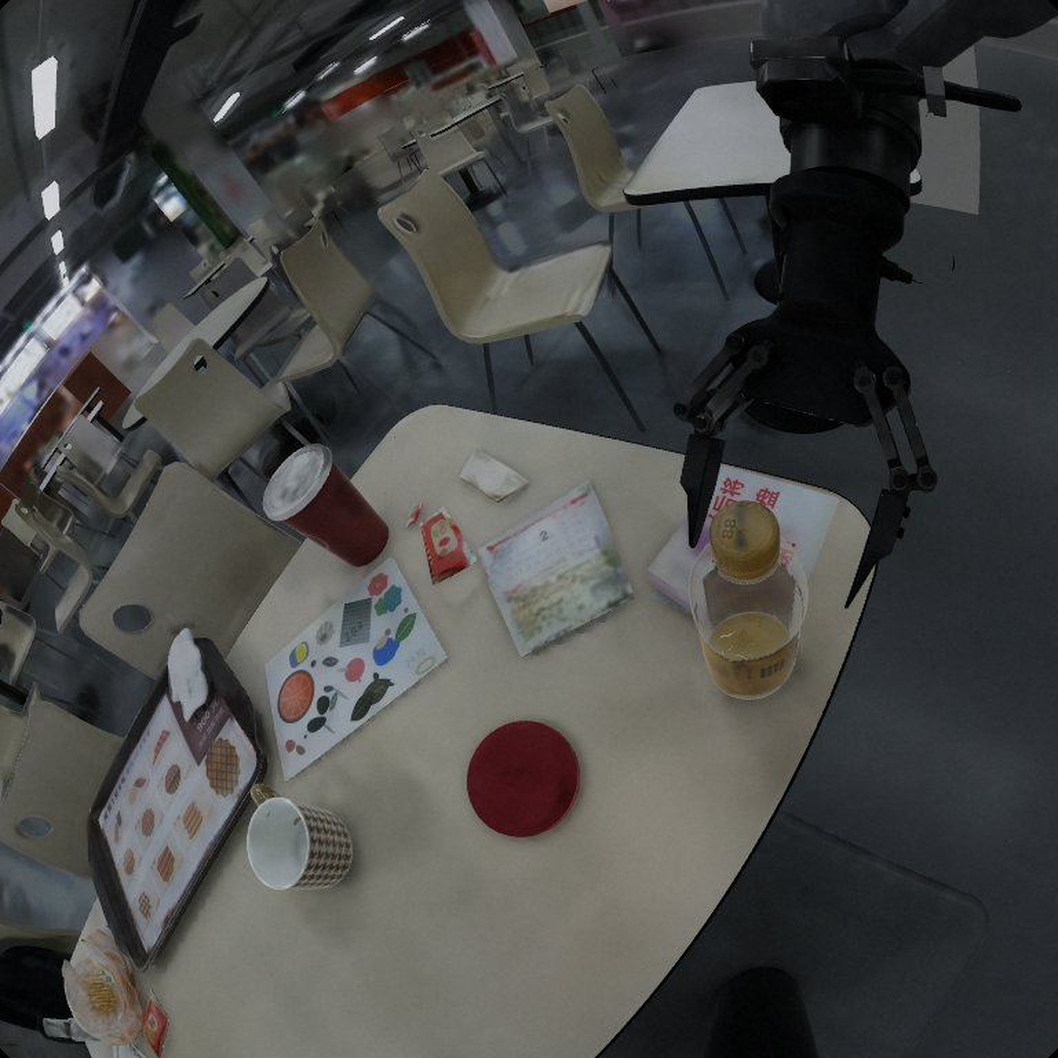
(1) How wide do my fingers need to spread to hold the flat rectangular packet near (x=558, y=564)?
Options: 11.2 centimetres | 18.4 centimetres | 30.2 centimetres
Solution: 11.2 centimetres
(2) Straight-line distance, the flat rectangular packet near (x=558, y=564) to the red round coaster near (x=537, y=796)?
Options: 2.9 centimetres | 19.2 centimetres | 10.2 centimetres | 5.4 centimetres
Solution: 19.2 centimetres
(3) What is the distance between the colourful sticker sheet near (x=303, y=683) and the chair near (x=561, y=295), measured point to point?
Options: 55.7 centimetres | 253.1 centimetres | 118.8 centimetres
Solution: 118.8 centimetres
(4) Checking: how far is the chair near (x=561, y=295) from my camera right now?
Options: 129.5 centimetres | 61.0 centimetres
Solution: 129.5 centimetres
